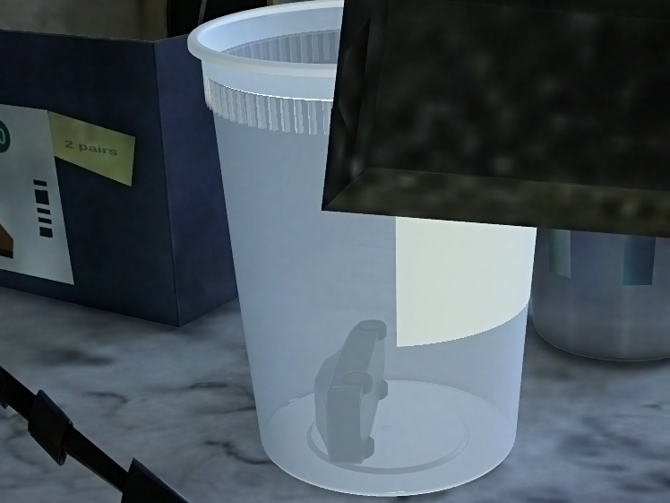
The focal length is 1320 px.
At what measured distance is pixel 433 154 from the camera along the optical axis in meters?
0.22

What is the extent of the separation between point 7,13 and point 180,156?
32.0 centimetres

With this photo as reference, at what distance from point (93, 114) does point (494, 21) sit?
1.113 ft

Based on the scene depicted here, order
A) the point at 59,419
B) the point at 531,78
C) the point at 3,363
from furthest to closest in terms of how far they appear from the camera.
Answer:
the point at 3,363, the point at 531,78, the point at 59,419

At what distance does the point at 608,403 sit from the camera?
1.515ft

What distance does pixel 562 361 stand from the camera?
49.6 centimetres

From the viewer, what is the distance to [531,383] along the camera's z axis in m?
0.48

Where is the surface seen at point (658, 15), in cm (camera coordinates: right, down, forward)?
(5.2, -3.8, 21.2)

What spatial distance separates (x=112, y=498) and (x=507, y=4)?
0.25 metres

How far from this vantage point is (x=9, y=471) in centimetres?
43.0

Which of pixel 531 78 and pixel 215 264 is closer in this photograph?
pixel 531 78

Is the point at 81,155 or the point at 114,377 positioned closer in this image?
the point at 114,377

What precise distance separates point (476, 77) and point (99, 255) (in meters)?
0.36

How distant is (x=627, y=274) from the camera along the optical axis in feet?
1.56

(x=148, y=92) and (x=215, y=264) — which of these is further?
(x=215, y=264)

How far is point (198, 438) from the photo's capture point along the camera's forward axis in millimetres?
447

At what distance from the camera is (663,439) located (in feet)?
1.43

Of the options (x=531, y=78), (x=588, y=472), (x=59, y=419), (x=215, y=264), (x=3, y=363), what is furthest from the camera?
(x=215, y=264)

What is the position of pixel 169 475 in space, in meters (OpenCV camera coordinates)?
(-0.053, 0.072, 0.424)

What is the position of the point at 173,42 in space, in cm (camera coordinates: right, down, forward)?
(-6.3, -8.1, 51.0)

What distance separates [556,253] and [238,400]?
129 millimetres

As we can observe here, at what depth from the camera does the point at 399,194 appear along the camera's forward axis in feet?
0.73

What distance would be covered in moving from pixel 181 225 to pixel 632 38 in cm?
33.7
